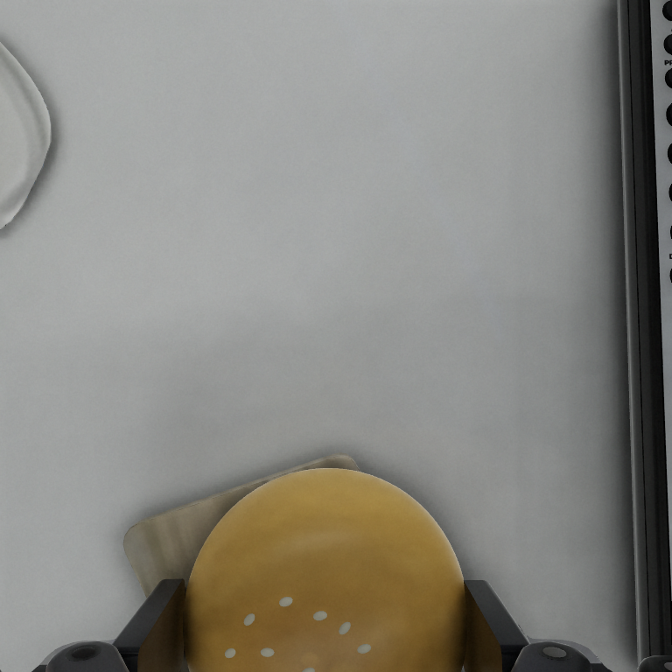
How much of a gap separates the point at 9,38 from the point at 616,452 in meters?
0.208

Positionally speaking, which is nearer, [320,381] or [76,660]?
[76,660]

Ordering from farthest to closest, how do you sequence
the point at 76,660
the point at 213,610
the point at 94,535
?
the point at 94,535 → the point at 213,610 → the point at 76,660

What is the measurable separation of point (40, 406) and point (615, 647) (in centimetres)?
17.2

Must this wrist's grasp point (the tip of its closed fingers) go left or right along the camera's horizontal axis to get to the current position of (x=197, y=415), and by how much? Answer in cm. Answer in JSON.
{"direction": "left", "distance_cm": 3.6}

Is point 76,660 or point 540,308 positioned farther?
point 540,308

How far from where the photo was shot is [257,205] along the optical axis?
163mm

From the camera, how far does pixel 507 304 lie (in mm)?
163

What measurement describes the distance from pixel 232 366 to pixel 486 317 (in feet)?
0.239

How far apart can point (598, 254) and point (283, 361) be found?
0.094 meters

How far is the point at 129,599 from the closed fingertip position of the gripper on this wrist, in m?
0.054

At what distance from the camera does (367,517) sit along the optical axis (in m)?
0.134

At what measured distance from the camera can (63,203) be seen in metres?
0.163

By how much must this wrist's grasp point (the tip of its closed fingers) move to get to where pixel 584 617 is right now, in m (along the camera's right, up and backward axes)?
(0.071, -0.004, -0.005)

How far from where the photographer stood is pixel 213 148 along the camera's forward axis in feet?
0.539

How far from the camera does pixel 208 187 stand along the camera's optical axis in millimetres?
164

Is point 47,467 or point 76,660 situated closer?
point 76,660

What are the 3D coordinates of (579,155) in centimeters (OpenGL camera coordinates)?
(7.0, 5.2, -16.5)

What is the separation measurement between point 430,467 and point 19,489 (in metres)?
0.113

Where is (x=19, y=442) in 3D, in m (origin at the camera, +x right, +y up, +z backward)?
(-0.087, -0.029, -0.159)

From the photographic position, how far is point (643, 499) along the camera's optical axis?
144 mm

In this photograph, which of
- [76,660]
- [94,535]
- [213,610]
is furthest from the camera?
[94,535]

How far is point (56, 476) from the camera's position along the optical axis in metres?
0.159

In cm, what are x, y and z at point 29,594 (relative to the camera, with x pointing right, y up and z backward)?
(-8.4, -7.0, -15.7)

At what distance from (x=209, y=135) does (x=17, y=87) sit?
0.177ft

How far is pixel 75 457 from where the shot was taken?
0.159 meters
